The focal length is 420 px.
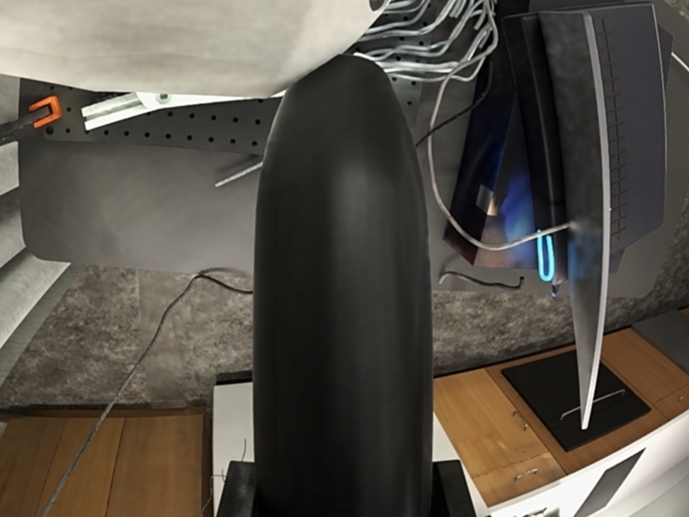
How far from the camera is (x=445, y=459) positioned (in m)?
1.317

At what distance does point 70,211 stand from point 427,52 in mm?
488

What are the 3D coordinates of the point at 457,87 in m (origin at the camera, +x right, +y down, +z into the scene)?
(0.149, -0.223, 0.499)

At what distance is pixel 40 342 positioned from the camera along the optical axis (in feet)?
4.786

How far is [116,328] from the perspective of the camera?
1.531 m

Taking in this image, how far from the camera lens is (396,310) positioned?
2.90 inches

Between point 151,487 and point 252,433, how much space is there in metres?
0.454

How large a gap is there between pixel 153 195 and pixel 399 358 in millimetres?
474

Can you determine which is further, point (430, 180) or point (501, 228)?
point (430, 180)

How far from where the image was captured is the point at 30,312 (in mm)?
741

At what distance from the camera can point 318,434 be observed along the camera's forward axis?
0.068 metres

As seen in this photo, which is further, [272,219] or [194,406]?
[194,406]

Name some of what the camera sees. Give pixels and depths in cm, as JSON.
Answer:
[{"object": "black cylinder", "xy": [321, 224], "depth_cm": 7.4}, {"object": "laptop", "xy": [600, 78], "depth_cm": 17.8}, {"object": "kitchen drawer", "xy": [493, 493], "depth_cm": 130.6}]

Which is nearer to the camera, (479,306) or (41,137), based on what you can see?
(41,137)

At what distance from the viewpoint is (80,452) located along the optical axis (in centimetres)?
32.8

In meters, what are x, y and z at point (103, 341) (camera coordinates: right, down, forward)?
(-1.018, 0.354, 1.538)

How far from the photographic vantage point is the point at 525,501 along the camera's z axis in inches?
49.10

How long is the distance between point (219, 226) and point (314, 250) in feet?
1.505
